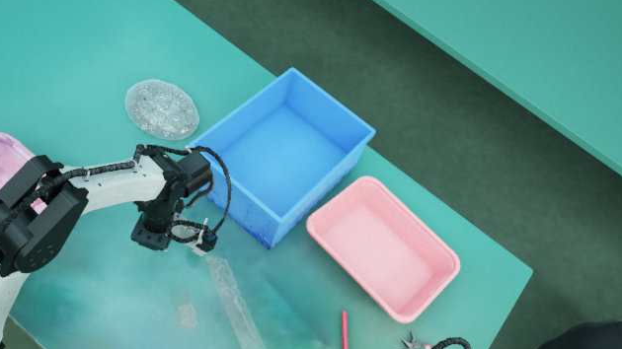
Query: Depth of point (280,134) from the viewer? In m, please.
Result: 1.41 metres
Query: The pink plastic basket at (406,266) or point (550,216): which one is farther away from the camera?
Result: point (550,216)
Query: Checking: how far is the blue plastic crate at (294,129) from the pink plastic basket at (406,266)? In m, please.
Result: 0.42 metres
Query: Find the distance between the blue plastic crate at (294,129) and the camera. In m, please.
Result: 1.42 metres
